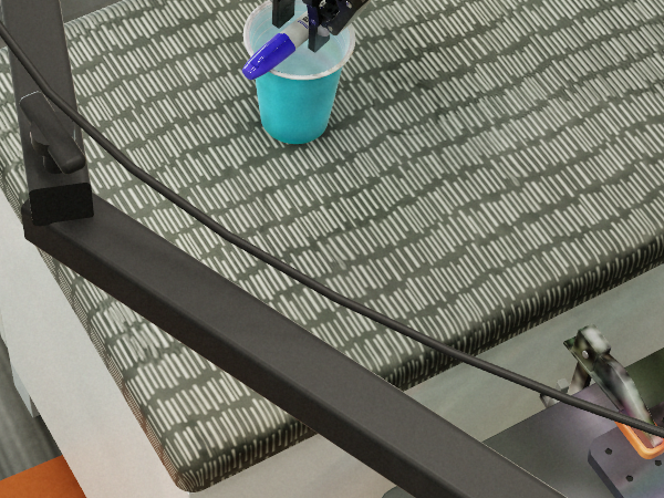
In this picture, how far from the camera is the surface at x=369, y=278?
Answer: around 172cm
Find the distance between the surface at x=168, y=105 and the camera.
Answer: around 181cm
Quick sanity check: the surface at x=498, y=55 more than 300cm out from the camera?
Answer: nope
